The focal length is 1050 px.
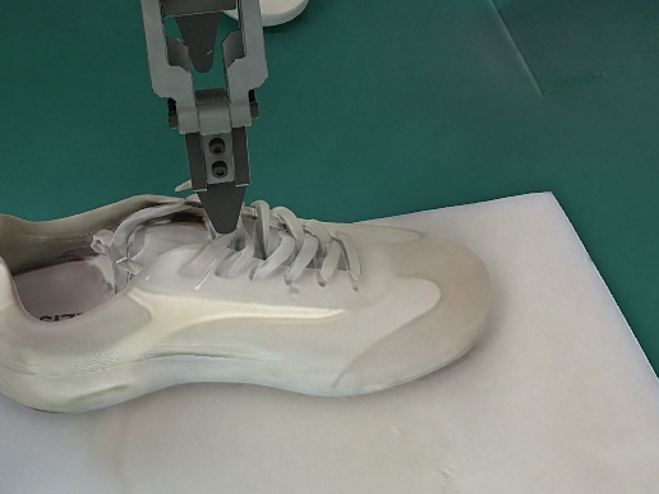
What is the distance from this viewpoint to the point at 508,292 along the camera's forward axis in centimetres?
52.9

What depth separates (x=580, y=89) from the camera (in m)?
0.659

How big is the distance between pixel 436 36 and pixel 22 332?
378 millimetres

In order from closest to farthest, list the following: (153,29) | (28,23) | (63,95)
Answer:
(153,29), (63,95), (28,23)

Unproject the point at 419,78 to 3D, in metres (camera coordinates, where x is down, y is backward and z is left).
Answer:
(-0.106, -0.668, -0.057)

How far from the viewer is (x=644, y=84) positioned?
662mm

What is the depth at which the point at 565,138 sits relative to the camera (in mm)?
625

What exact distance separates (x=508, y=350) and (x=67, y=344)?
0.207 meters

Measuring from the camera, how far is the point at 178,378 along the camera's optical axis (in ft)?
1.583

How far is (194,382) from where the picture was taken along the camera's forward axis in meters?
0.488

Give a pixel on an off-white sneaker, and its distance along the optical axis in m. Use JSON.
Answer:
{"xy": [160, 258], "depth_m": 0.431}

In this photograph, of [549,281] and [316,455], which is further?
[549,281]

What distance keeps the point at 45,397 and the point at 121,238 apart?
8.2 cm

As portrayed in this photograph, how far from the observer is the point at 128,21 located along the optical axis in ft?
2.353

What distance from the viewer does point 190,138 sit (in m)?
0.343

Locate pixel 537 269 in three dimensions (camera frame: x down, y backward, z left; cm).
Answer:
(1.2, -54.0, -10.6)

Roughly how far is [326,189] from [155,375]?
0.169 m

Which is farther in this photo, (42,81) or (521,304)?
(42,81)
